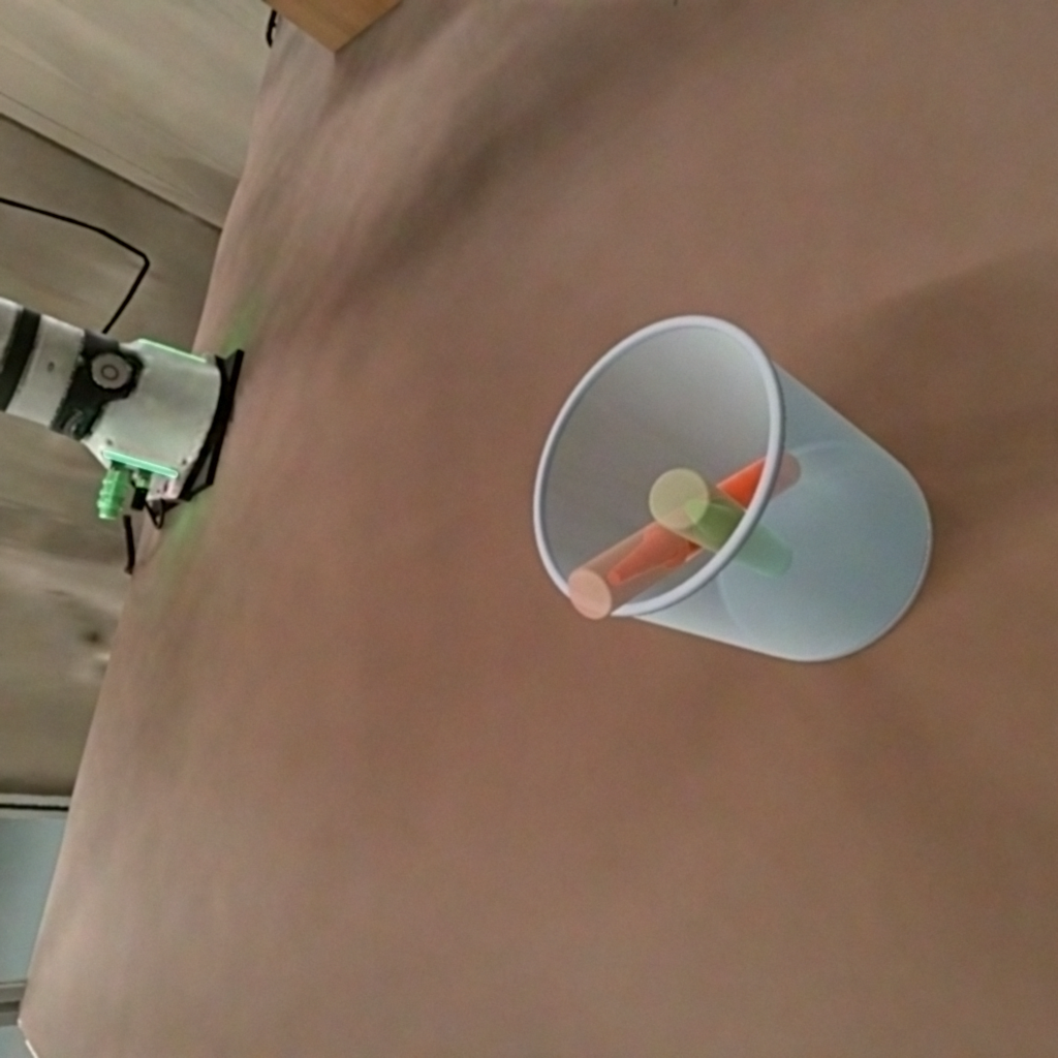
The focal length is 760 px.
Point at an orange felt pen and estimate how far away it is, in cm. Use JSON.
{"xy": [613, 579], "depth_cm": 19.5}
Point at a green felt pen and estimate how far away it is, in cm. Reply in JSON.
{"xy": [709, 527], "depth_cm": 17.9}
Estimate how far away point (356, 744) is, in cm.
47.7
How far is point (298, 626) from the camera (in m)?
0.588
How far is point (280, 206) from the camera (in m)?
0.969
